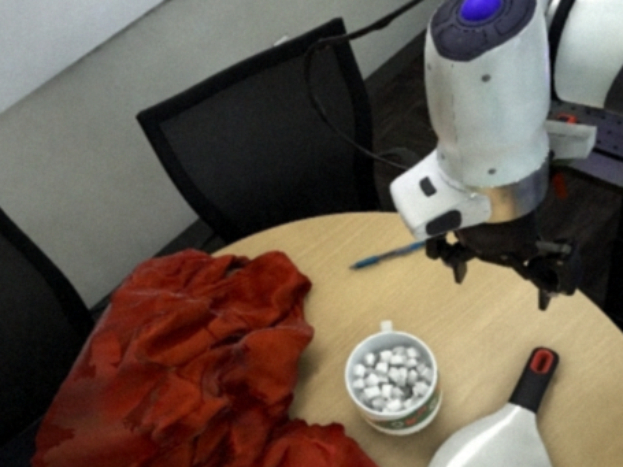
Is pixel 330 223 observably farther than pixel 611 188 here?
Yes

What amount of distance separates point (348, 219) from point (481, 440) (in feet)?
1.540

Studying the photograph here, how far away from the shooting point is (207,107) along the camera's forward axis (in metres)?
1.177

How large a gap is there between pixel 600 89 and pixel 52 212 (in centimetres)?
165.4

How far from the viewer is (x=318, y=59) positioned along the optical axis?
118.2 cm

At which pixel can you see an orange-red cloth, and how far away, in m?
(145, 375), 0.817 m

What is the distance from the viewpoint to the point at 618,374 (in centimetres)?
75.4

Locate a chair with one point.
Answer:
[8,333]

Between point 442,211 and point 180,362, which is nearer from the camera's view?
point 442,211

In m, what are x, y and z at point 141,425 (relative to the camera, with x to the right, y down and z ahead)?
(-0.227, 0.255, 0.743)

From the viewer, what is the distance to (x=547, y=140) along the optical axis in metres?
0.463

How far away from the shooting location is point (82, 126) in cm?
168.0

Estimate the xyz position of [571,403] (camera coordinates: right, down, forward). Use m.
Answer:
(0.329, 0.216, 0.745)

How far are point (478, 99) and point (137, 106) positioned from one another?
155.7cm

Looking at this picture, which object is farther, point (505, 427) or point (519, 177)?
point (505, 427)

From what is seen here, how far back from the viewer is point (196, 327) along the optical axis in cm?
84.2

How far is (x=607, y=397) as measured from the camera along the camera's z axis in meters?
0.738

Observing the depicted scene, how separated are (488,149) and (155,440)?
549mm

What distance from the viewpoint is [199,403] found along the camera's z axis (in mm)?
752
